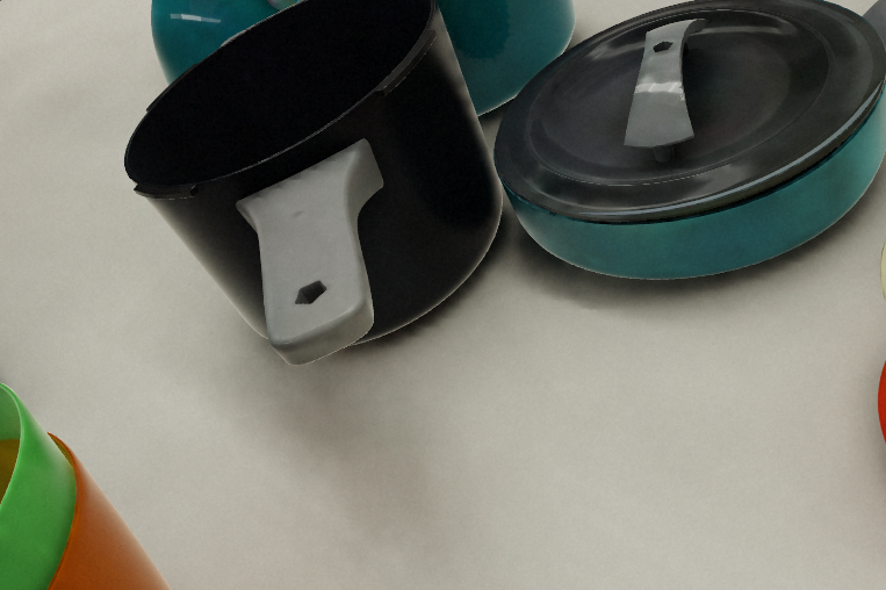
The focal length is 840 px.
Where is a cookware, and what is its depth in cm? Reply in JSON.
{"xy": [689, 80], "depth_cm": 26.3}
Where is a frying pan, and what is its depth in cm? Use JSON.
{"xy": [762, 238], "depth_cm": 22.1}
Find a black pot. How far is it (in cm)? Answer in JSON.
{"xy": [278, 196], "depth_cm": 22.4}
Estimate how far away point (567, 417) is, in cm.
22.4
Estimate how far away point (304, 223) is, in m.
0.21
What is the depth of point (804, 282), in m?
0.22
